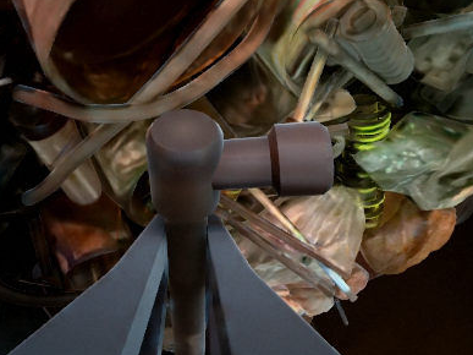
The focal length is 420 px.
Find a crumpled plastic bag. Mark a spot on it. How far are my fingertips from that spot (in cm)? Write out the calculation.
Where the fingertips would meet: pixel (187, 230), depth ~ 11.8 cm
Crumpled plastic bag: pixel (429, 173), depth ~ 45.9 cm
Forward = object depth - fingertip depth = 45.9 - 11.8 = 34.1 cm
Right of the fingertips ~ 24.6 cm
Down from the fingertips ~ 1.3 cm
Straight-line distance = sqrt(forward**2 + right**2 + down**2) = sqrt(34.1**2 + 24.6**2 + 1.3**2) = 42.1 cm
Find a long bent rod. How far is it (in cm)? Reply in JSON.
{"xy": [218, 16], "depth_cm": 34.2}
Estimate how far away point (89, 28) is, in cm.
38.8
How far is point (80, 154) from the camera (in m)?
0.417
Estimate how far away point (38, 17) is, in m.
0.323
